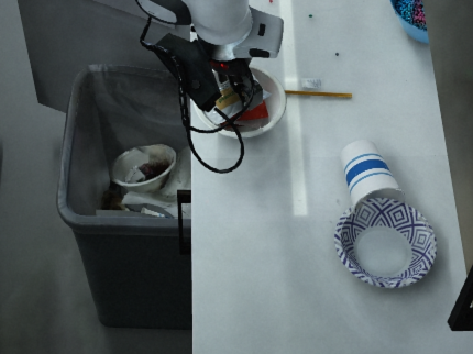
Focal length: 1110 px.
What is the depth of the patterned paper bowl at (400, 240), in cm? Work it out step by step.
True size ≈ 16.2 cm
Edge pixels: (334, 242), (436, 242)
Size in the image = 436 − 334 = 102 px
Distance from the camera = focal length × true size / size in the image = 1110 × 16.2 / 102 = 176.3 cm
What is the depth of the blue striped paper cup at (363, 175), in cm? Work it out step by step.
True size ≈ 7.0 cm
Edge pixels: (346, 180), (389, 169)
Size in the image = √((389 − 346)² + (180 − 169)²) = 44 px
Distance from the camera = focal length × true size / size in the image = 1110 × 7.0 / 44 = 176.6 cm
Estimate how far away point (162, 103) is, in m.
2.380
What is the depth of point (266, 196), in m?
1.827
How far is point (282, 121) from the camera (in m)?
1.913
